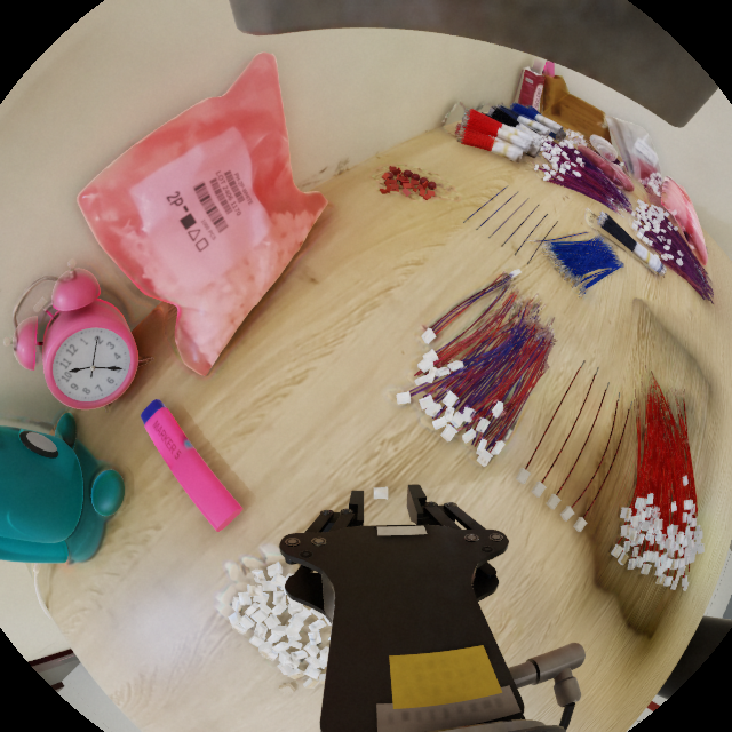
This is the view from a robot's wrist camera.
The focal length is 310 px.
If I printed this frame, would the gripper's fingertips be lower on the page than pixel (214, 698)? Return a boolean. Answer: False
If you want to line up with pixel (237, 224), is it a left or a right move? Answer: Left
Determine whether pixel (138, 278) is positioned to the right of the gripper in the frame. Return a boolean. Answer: False
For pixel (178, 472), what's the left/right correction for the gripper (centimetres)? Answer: 14.2 centimetres to the left
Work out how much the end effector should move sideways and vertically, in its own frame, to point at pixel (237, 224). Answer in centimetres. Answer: 10.7 centimetres to the left, 18.3 centimetres up
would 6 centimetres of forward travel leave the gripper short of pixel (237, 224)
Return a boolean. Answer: False
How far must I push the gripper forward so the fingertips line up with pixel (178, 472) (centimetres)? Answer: 0.7 centimetres
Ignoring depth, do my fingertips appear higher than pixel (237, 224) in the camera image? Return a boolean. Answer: False
